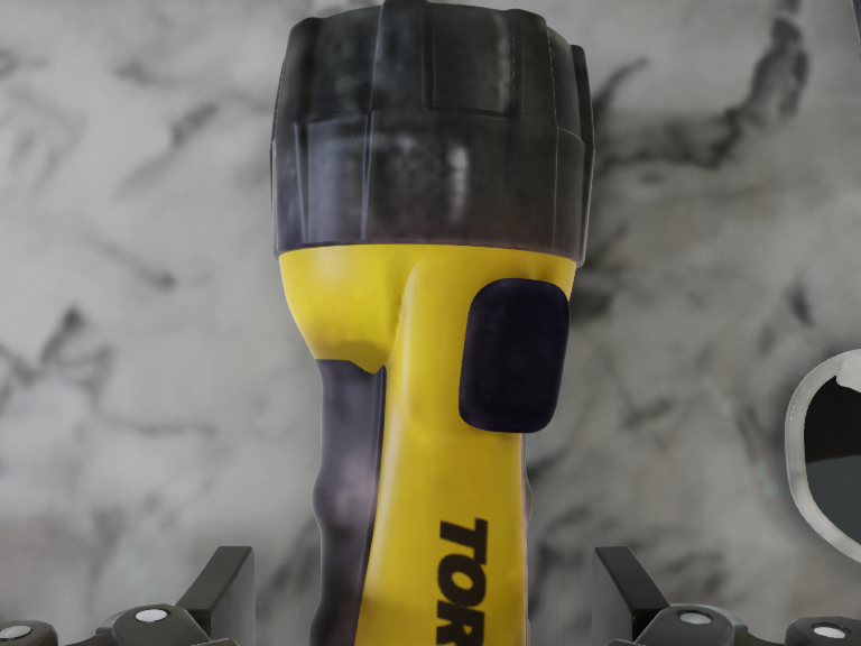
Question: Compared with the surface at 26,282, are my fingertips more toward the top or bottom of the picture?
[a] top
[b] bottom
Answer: [b] bottom

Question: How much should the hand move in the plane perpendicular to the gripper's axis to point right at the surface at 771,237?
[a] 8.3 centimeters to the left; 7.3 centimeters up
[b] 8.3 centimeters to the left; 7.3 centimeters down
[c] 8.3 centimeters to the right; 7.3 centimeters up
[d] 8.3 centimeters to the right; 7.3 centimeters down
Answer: [c] 8.3 centimeters to the right; 7.3 centimeters up

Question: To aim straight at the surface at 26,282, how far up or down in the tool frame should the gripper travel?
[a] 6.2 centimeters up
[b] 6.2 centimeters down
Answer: [a] 6.2 centimeters up

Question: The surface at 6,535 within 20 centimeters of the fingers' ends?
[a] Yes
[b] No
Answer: [a] Yes

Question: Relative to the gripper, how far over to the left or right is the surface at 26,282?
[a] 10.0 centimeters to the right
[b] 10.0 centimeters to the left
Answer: [b] 10.0 centimeters to the left

